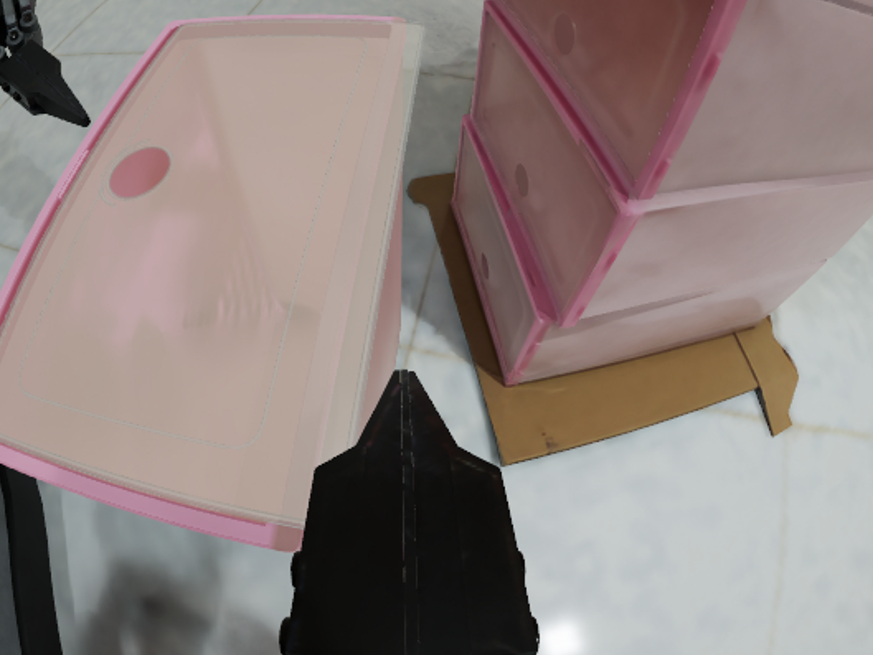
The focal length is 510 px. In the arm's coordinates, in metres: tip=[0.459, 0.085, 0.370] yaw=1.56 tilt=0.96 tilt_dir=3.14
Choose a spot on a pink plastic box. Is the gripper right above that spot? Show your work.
Pink plastic box: pixel (266, 337)
Spot straight below the gripper: (398, 511)
Offset right in the image ≈ -0.034 m
Offset up in the image ≈ 0.016 m
Image right, in the arm's axes = (cos(yaw), sin(yaw)) = (cos(1.56), sin(1.56)) = (0.011, 1.000)
Image up, in the arm's axes = (-sin(yaw), cos(yaw)) = (-1.000, 0.011)
Move = offset right × image right + offset up × image up = -0.034 × (0.011, 1.000) + 0.016 × (-1.000, 0.011) = (-0.016, -0.034) m
Target = tip + move = (0.459, 0.085) + (-0.016, -0.034) = (0.443, 0.051) m
Distance to move = √((-0.016)² + (-0.034)²) = 0.038 m
Lined up (within 0.02 m)? 0.038 ≥ 0.02, so no
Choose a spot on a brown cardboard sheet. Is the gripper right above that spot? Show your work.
Brown cardboard sheet: pixel (669, 393)
Spot straight below the gripper: (398, 511)
Offset right in the image ≈ 0.244 m
Offset up in the image ≈ 0.088 m
Image right, in the arm's axes = (cos(yaw), sin(yaw)) = (cos(1.56), sin(1.56)) = (0.011, 1.000)
Image up, in the arm's axes = (-sin(yaw), cos(yaw)) = (-1.000, 0.011)
Move = offset right × image right + offset up × image up = 0.244 × (0.011, 1.000) + 0.088 × (-1.000, 0.011) = (-0.085, 0.245) m
Target = tip + move = (0.459, 0.085) + (-0.085, 0.245) = (0.374, 0.330) m
Distance to move = √((-0.085)² + 0.245²) = 0.259 m
Lined up (within 0.02 m)? 0.259 ≥ 0.02, so no
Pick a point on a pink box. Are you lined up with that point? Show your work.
Pink box: pixel (608, 249)
Spot straight below the gripper: (398, 511)
Offset right in the image ≈ 0.103 m
Offset up in the image ≈ 0.101 m
Image right, in the arm's axes = (cos(yaw), sin(yaw)) = (cos(1.56), sin(1.56)) = (0.011, 1.000)
Image up, in the arm's axes = (-sin(yaw), cos(yaw)) = (-1.000, 0.011)
Move = offset right × image right + offset up × image up = 0.103 × (0.011, 1.000) + 0.101 × (-1.000, 0.011) = (-0.100, 0.104) m
Target = tip + move = (0.459, 0.085) + (-0.100, 0.104) = (0.359, 0.189) m
Distance to move = √((-0.100)² + 0.104²) = 0.144 m
Lined up (within 0.02 m)? 0.144 ≥ 0.02, so no
